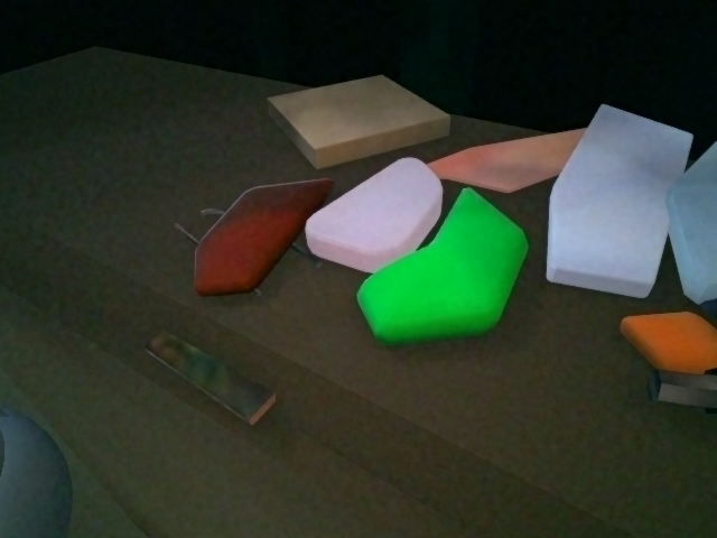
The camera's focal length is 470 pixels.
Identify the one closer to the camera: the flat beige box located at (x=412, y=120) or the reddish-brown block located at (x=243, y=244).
The reddish-brown block

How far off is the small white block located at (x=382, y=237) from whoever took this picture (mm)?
~172mm

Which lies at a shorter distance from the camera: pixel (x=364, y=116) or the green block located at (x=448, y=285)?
The green block located at (x=448, y=285)

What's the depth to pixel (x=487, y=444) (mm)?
~122mm

